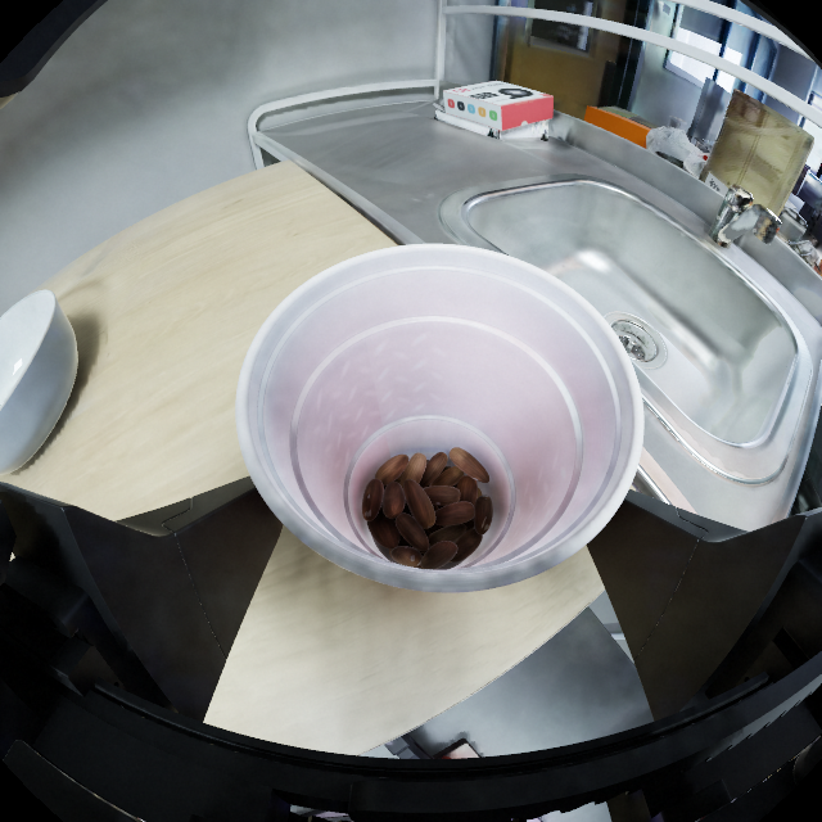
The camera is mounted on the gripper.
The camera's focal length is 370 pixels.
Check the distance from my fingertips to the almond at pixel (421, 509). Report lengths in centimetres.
5.1
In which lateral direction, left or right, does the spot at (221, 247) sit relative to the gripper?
left
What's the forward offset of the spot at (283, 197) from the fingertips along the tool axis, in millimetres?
349
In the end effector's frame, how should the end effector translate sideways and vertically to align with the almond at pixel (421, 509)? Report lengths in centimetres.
0.3 to the left / 3.1 down
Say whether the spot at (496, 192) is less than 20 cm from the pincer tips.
No
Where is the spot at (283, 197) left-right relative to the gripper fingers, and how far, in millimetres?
172 to the left
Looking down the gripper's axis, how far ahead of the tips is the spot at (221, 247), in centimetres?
26.6
